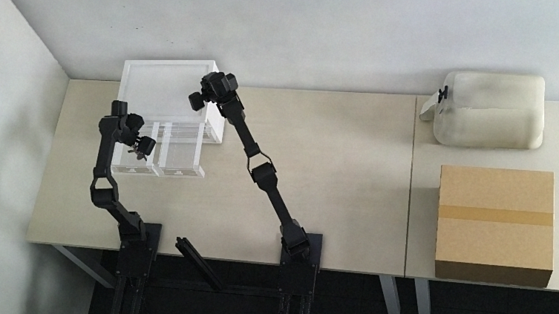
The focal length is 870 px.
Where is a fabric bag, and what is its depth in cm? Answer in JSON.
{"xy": [500, 124], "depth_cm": 291.8}
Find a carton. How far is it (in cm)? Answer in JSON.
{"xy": [506, 204], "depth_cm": 277.8}
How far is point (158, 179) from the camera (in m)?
3.270
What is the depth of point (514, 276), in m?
2.774
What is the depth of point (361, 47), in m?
2.985
